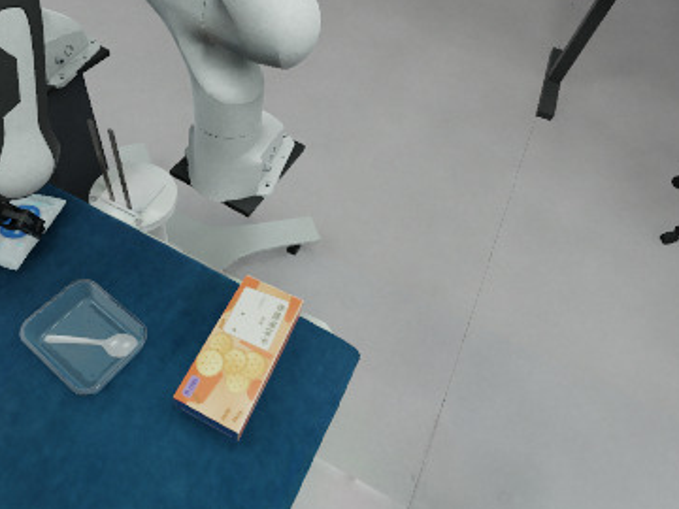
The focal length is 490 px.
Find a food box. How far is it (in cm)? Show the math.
Pixel: (253, 342)
Edge pixels: (203, 423), (271, 285)
Apparent size = √((271 - 203)² + (423 - 285)²) = 154 px
Real size ≈ 20.3 cm
Depth = focal length · real size / apparent size = 490 · 20.3 / 154 = 64.6 cm
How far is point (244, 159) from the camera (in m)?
0.799
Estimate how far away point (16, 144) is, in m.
0.479
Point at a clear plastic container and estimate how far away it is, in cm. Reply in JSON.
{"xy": [97, 311], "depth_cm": 71.3}
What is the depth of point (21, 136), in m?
0.479
